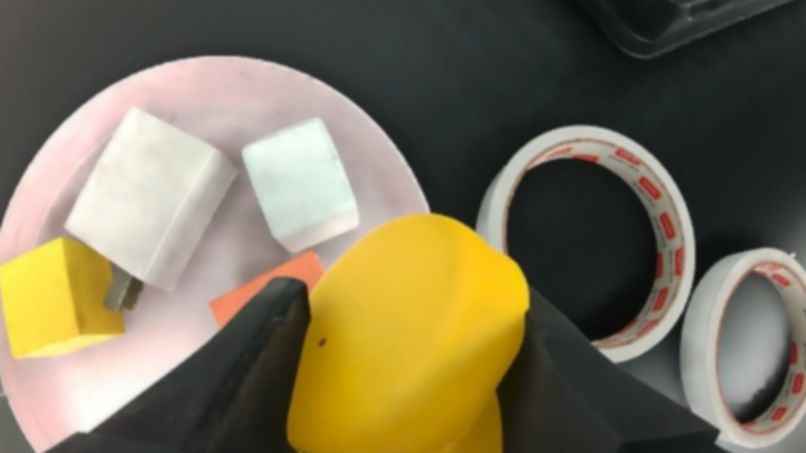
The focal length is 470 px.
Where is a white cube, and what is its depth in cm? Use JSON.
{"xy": [294, 193], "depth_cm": 13.6}
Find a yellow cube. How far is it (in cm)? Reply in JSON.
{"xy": [70, 300], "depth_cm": 12.9}
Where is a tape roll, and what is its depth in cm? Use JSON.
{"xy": [682, 250], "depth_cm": 16.1}
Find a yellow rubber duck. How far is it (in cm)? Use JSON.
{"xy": [400, 373], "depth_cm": 5.7}
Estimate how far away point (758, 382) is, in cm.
17.8
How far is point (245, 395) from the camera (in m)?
0.052
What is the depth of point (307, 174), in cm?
13.6
